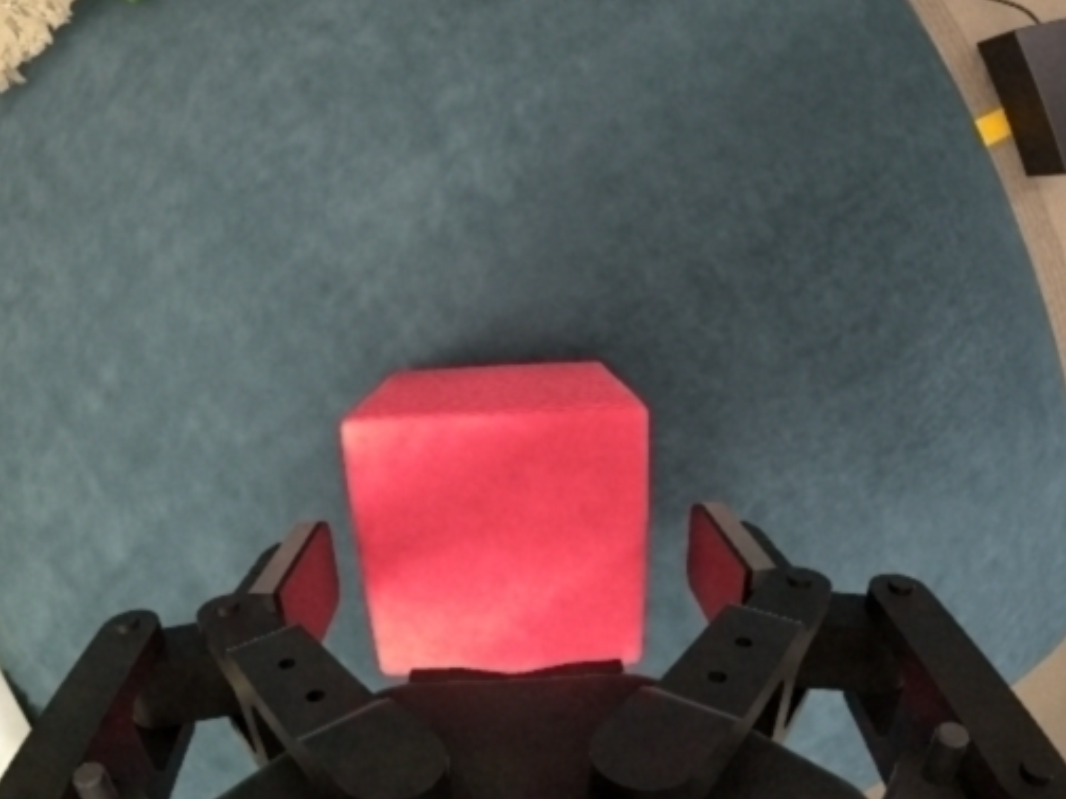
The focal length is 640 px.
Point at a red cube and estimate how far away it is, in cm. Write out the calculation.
Position in the image: (501, 530)
Edge pixels: (354, 526), (648, 512)
Size in pixels = sqrt((648 - 354)^2 + (526 - 512)^2) = 294 px
True size ≈ 7.0 cm
Depth = focal length * true size / size in pixels = 640 * 7.0 / 294 = 15.2 cm
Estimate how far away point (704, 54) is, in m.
0.173
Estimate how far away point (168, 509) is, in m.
0.221
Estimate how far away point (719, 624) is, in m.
0.086
